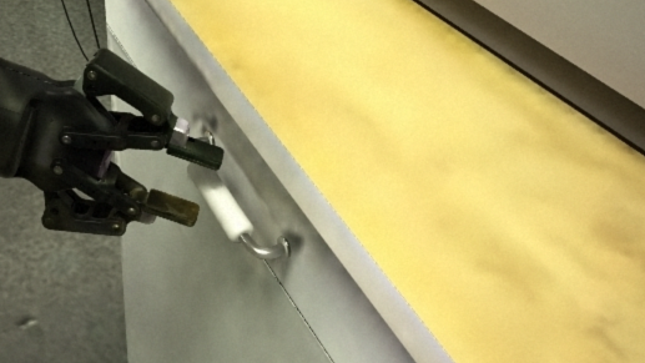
Prompt: How much distance lies between the spot at pixel 539,124 and the spot at pixel 258,326, point to point? Answer in millimetres. Digits only.
Response: 278

Prompt: How much distance lies between the spot at pixel 502,179 and the spot at pixel 252,161, point to point? Answer in millimetres. Digits only.
Response: 178

Prompt: How much distance lies between the spot at pixel 487,112 and the spot at pixel 161,311, point to point? Answer in millimetres. Digits only.
Response: 543

Prompt: Tell me the distance from the viewpoint to the spot at pixel 539,124. Answer in millimetres. Digits only.
Response: 470

